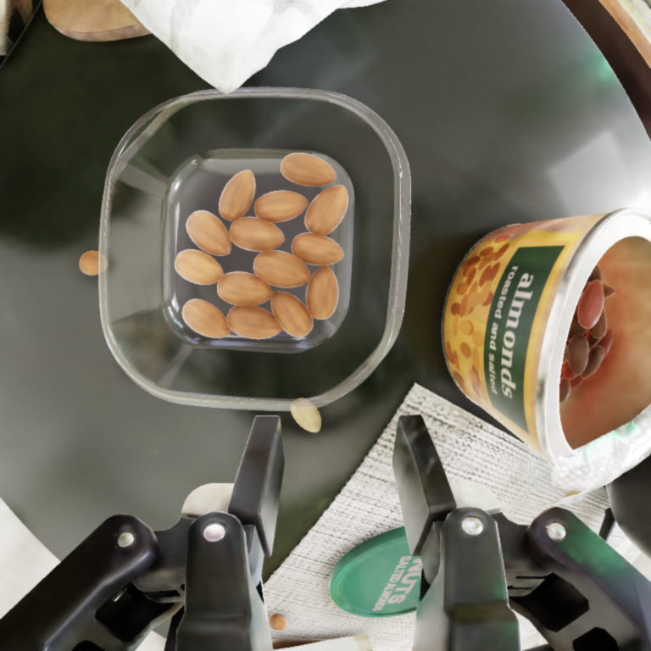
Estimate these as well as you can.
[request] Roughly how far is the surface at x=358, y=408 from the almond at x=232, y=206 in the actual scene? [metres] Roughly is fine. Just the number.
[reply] 0.09
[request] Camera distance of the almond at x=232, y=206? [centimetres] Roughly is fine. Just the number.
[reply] 10
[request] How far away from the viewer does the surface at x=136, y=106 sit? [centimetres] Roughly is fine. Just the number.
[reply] 10
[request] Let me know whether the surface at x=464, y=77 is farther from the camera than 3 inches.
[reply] Yes.
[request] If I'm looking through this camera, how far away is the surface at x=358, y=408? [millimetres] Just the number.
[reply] 128
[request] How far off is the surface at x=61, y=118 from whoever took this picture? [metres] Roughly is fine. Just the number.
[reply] 0.09
